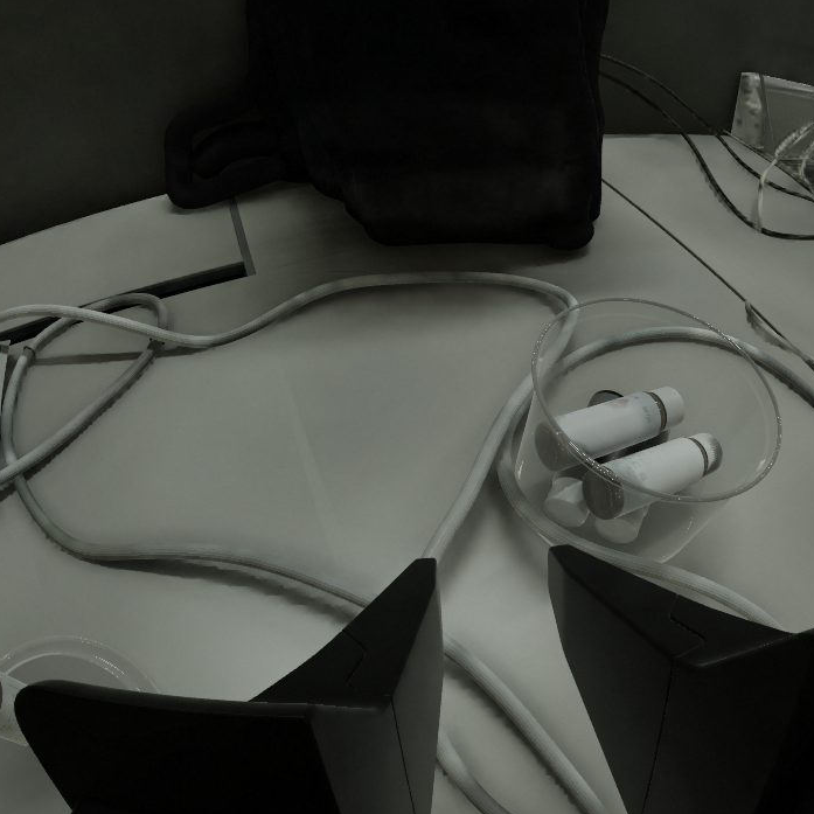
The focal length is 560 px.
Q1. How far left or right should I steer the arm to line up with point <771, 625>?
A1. right 0.14m

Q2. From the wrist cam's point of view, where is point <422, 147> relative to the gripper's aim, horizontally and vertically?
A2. left 0.02m / up 0.15m

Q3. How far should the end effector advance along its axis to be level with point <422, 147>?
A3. 0.28m

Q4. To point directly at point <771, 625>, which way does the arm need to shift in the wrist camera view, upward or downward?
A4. down

